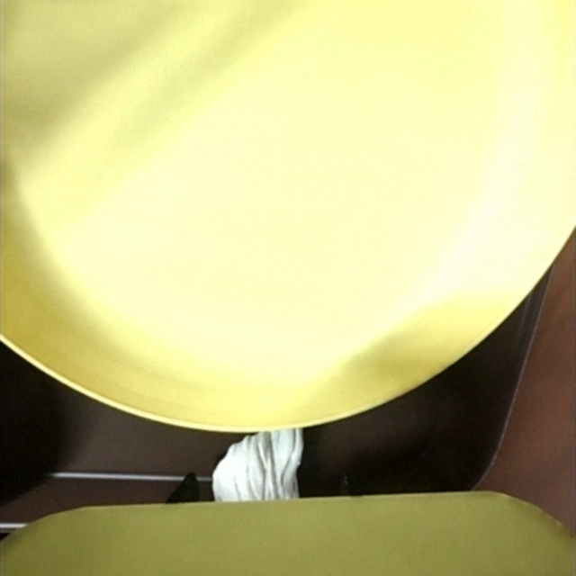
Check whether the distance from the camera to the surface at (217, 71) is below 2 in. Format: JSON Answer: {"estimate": false}
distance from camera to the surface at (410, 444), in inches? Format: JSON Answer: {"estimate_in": 4}
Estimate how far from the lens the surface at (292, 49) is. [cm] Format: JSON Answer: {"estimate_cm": 7}
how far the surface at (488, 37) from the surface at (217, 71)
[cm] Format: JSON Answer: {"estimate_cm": 8}
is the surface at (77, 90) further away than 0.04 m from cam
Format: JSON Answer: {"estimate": true}
